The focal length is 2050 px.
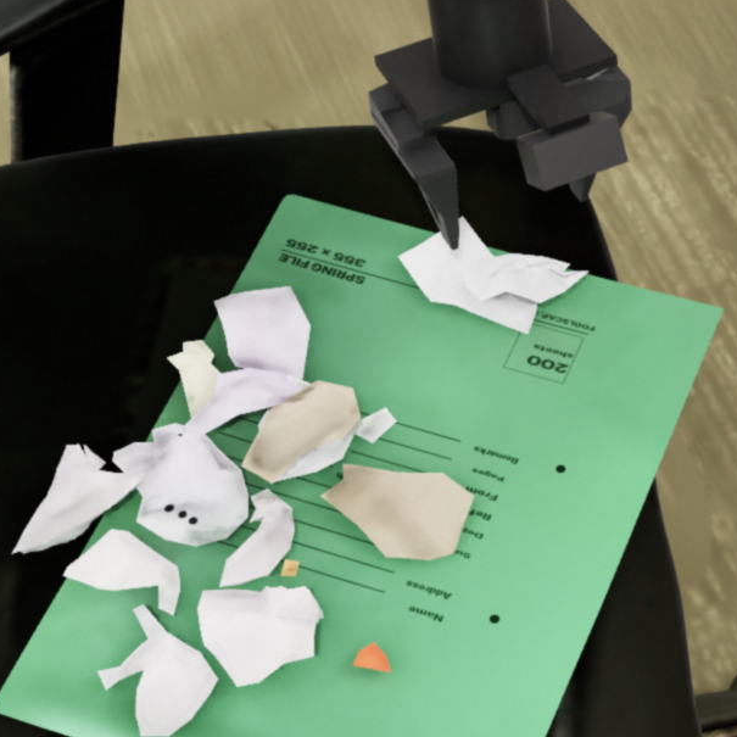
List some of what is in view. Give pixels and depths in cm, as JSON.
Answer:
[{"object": "pale pinkish white paper scrap", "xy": [268, 323], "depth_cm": 109.5}, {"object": "white crumpled paper", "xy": [514, 271], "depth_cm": 108.7}]

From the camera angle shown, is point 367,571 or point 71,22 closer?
point 367,571

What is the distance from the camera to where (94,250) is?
1165 millimetres

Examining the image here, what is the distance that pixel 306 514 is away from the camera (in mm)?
1038

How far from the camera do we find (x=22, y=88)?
4.053 feet

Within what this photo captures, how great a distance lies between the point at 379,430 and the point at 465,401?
49 mm

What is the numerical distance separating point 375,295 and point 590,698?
0.267m

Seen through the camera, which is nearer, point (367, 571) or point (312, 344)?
point (367, 571)

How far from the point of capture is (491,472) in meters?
1.043

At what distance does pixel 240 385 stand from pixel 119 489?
8.3 centimetres

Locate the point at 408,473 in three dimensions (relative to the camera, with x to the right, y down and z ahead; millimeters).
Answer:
(20, 53, 1034)

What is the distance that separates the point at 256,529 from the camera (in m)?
1.035

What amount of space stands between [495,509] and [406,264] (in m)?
0.161

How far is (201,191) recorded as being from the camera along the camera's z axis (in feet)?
3.890

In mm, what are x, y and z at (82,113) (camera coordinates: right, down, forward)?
(-174, -155, 1254)

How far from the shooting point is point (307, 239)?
1148 millimetres

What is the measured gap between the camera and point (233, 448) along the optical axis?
106.8 cm

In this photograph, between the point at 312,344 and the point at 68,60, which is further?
the point at 68,60
